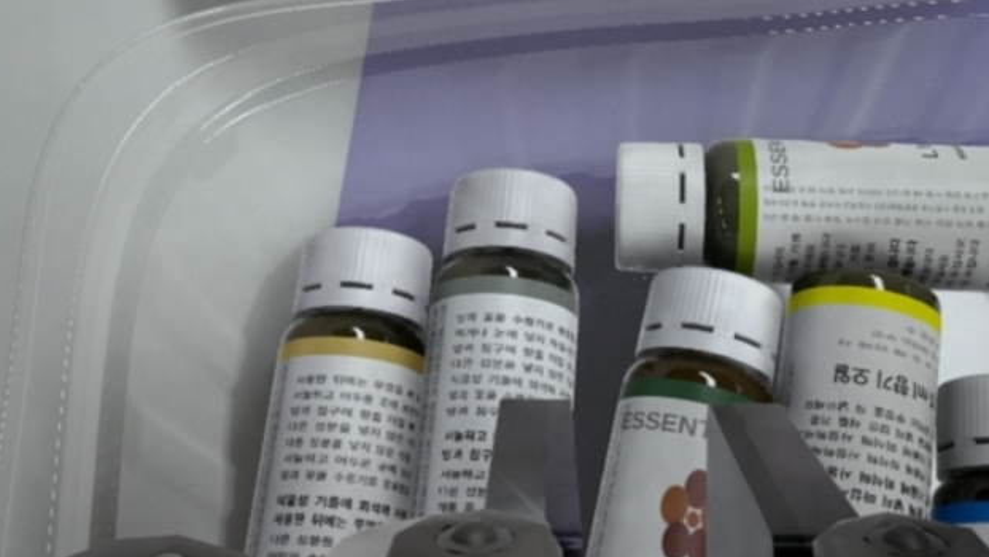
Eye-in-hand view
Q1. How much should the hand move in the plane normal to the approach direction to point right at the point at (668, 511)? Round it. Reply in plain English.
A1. The in-plane displacement from the gripper axis to the point at (668, 511) amounts to 0.01 m to the right and 0.02 m down.

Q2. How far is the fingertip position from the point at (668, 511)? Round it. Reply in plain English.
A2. The fingertips are 0.05 m from the point at (668, 511).

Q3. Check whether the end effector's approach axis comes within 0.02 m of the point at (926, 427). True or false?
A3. False

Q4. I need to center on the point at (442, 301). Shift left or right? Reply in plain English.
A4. Left!

